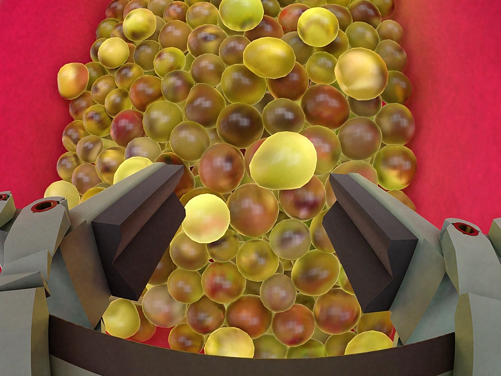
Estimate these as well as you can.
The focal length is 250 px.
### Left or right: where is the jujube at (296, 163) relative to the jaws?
right

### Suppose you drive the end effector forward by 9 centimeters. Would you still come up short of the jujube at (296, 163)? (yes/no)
no

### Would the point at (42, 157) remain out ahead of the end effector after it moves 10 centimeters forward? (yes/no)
no

